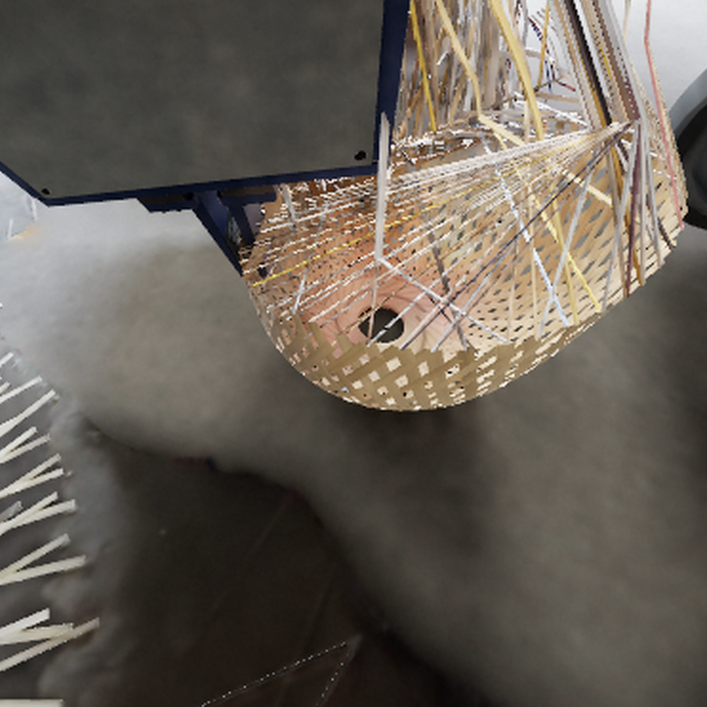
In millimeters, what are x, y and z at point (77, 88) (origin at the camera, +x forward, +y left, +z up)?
(85, 86, 81)

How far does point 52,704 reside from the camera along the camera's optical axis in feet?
0.530

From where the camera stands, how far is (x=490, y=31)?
0.225 m

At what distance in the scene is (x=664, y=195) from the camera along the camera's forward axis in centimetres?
20.9

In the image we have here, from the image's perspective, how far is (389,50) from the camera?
95mm

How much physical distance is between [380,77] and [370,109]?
0.033 ft

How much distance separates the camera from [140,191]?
12.9 centimetres

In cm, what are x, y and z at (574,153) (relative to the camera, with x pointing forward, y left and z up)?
(11.3, -5.2, 5.4)

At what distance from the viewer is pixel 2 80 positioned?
78 millimetres

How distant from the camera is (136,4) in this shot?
71 mm

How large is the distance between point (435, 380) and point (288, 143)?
4.13 inches

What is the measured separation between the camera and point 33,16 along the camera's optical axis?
6.7 centimetres

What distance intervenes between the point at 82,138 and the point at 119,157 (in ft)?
0.042

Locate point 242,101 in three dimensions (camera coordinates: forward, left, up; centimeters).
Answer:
(10.0, 3.7, 7.7)

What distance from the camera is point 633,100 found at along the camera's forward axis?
0.105 meters

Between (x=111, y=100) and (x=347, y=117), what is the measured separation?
0.074 metres
